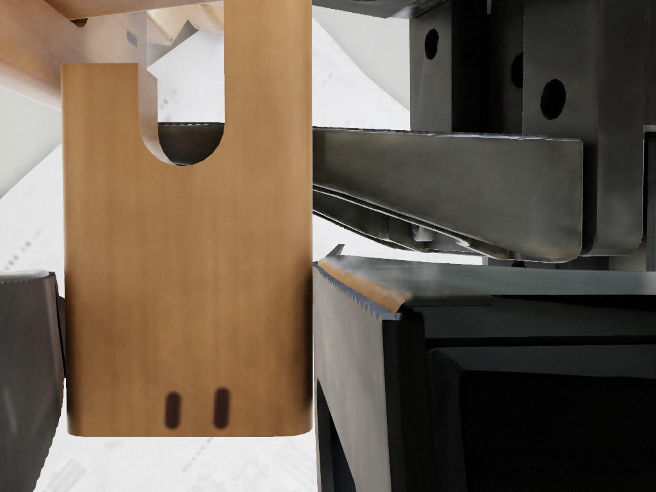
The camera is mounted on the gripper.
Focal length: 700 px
Is the surface at (264, 182) out past 1.2 inches from the camera?
[A] No
[B] Yes
Answer: B
Which is the more faraway one, the surface at (457, 200) or the surface at (173, 254)?
[A] the surface at (457, 200)
[B] the surface at (173, 254)
Answer: A
Could you check which is nearer to the camera, the surface at (4, 327) or the surface at (582, 426)?
[A] the surface at (582, 426)
[B] the surface at (4, 327)
Answer: A
Estimate the true distance between the surface at (264, 182) and the surface at (173, 254). [inches]
Answer: 0.5 inches
Looking at this photo, what's the depth of the surface at (291, 367)?
[A] 0.7 inches
[B] 3.0 inches
[C] 1.4 inches
Answer: B
Would you say the surface at (166, 379) sits under 1.4 inches away from the camera?
[A] No
[B] Yes
Answer: A
Tell me how far it is between the surface at (291, 367) and the surface at (457, 200).
[A] 1.8 inches
[B] 8.2 inches
[C] 3.8 inches
Answer: A
Next, the distance between the surface at (4, 327) and the surface at (166, 379).
[A] 1.2 inches
[B] 0.7 inches
Answer: B
